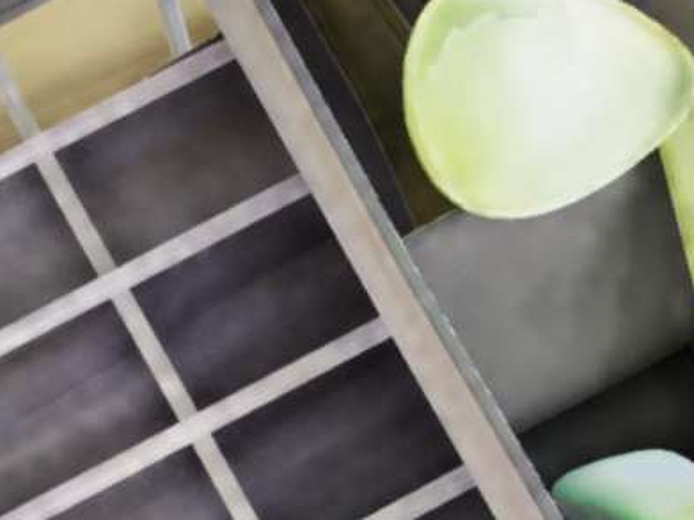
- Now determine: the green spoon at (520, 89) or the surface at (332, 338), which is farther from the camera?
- the surface at (332, 338)
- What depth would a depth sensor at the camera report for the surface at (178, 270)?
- 459 millimetres
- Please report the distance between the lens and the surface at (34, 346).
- 458 millimetres
